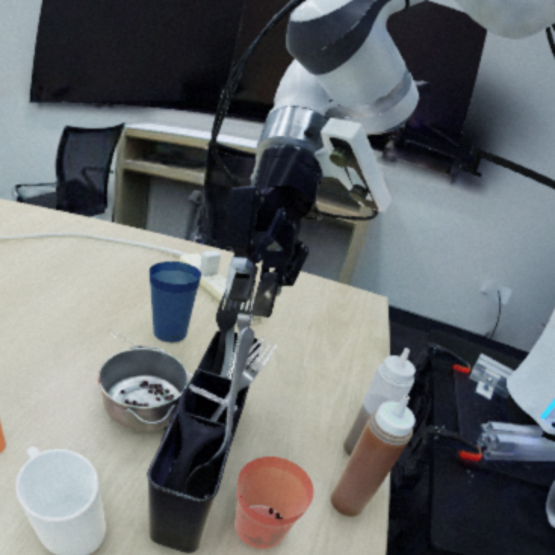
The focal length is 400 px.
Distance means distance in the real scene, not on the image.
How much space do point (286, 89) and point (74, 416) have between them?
48.9cm

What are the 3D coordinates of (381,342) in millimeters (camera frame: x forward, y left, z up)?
(793, -215, -130)

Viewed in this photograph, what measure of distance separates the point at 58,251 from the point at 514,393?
1018 millimetres

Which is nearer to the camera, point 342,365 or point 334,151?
point 334,151

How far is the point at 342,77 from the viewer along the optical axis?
368mm

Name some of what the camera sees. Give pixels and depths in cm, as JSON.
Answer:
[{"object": "blue cup", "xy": [186, 277], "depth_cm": 66.6}, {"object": "white mug", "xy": [65, 502], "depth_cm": 32.8}, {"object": "red brown sauce bottle", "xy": [356, 480], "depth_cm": 37.9}, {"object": "metal container", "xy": [121, 363], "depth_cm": 51.9}, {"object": "orange cup", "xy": [257, 493], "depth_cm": 38.8}, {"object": "chair", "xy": [79, 182], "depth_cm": 198.0}]

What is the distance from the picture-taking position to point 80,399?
48.0 cm

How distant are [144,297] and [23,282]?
27.2cm

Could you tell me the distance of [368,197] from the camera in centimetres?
44.0

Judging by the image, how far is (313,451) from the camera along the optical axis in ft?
1.614

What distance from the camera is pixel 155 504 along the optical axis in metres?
0.291

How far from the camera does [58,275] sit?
0.769 meters

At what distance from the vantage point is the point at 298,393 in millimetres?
595

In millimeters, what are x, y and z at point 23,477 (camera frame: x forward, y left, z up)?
(272, 228, -171)

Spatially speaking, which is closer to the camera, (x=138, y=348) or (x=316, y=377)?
(x=138, y=348)

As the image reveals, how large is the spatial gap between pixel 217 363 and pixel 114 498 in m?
0.211

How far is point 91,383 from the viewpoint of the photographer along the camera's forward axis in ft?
1.686

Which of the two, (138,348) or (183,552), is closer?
(183,552)
